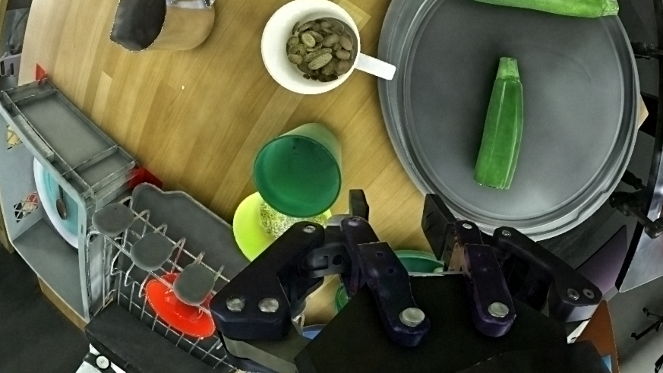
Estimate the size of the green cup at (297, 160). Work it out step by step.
Real size ≈ 7.9 cm
Opposite edges: (297, 127), (297, 217)
Size in pixels = 217 − 127 = 90 px
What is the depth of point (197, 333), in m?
0.36
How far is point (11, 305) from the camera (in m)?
0.64
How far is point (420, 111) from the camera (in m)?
0.28
